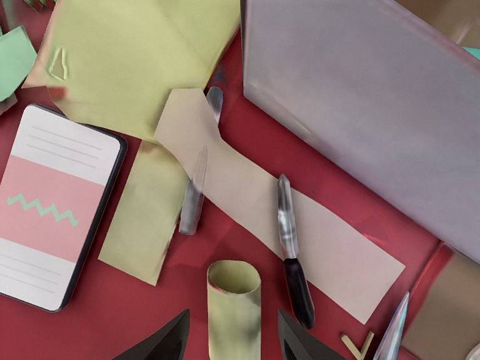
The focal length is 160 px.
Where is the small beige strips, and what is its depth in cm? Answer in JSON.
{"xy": [355, 350], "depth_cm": 12.7}
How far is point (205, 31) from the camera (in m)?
0.115
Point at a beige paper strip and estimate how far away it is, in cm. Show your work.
Location: (229, 167)
Opposite edges: (204, 195), (247, 158)
Span in the image = sqrt((247 - 204)^2 + (195 - 158)^2) = 57 px
Physical span: about 4.3 cm
Distance from the camera = focal length * physical span / span in the image = 160 * 4.3 / 57 = 12.1 cm
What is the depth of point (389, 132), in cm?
7.2
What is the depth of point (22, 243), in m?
0.124
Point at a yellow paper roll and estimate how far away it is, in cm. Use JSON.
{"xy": [237, 280], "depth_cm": 13.1}
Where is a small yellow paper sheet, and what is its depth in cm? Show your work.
Location: (156, 181)
Opposite edges: (119, 201), (177, 222)
Span in the image = sqrt((177 - 119)^2 + (222 - 201)^2) = 62 px
Physical span: about 4.9 cm
Distance from the camera = focal length * physical span / span in the image = 160 * 4.9 / 62 = 12.6 cm
